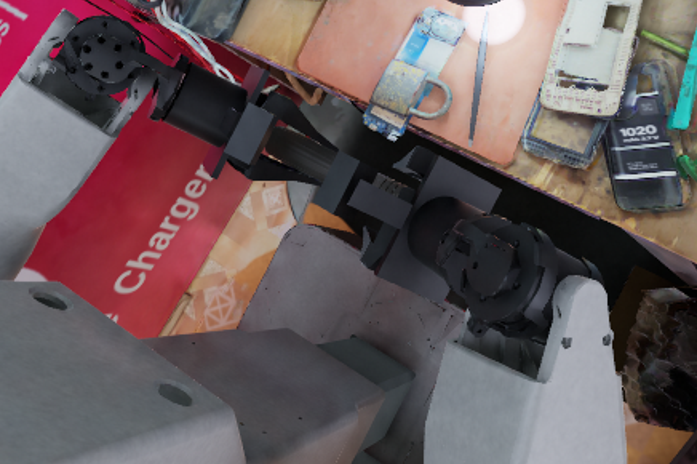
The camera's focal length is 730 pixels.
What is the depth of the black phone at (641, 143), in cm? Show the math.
Actual size ≈ 11.9 cm
Endpoints: (628, 77), (654, 207)
Size in the image = √((654 − 628)² + (207 − 77)²) = 133 px
Distance from the camera = focal length × actual size / size in the image = 730 × 11.9 / 133 = 65.3 cm
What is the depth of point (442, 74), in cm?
73.2
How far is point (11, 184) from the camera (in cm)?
60.8
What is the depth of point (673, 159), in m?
0.641
